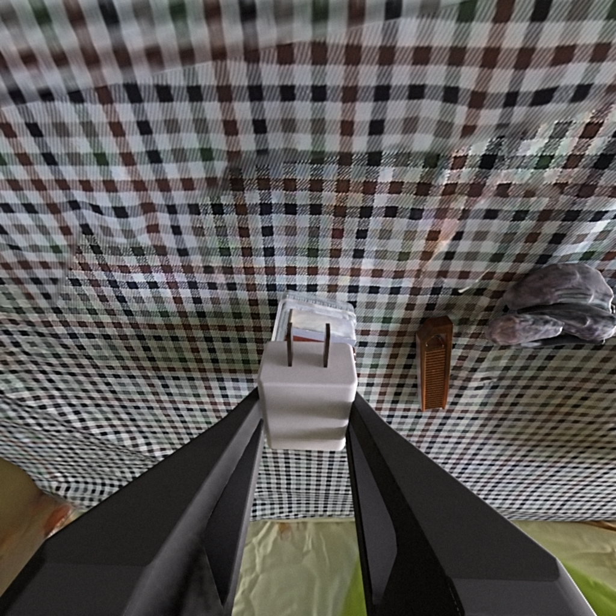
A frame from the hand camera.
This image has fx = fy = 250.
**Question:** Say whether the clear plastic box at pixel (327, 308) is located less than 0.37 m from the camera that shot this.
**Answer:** Yes.

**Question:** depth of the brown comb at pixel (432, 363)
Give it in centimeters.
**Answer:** Close to 19.6 cm.

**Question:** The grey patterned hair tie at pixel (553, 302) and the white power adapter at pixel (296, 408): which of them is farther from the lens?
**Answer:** I think the grey patterned hair tie.

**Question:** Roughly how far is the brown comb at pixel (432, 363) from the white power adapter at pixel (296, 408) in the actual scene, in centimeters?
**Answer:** Roughly 14.8 cm in a straight line.

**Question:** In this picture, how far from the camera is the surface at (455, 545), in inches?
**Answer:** 1.5 in or so.

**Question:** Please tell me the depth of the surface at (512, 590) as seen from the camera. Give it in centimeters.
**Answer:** Depth: 3.3 cm.

